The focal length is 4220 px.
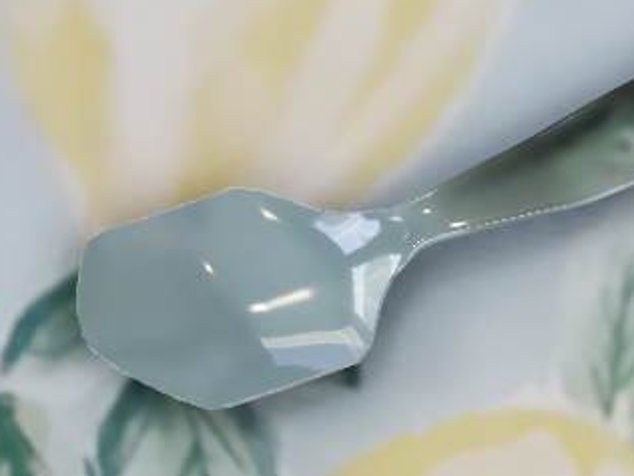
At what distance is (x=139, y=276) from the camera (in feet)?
1.97

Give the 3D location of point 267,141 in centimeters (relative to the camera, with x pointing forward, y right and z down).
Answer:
(61.3, -0.7, -1.4)

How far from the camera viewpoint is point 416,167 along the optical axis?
61.2 centimetres

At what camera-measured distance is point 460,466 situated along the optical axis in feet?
1.97

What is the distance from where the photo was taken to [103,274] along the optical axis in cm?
59.9

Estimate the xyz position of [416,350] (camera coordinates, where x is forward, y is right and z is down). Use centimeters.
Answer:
(60.5, 1.4, 1.6)

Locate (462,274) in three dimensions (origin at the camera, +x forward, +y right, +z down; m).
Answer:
(0.608, 0.021, 0.005)

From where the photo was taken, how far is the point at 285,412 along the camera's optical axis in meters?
0.60

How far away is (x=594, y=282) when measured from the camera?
60.7cm

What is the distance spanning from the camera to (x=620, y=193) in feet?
2.00

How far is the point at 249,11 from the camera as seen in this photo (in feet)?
2.03

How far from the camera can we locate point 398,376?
0.60 metres
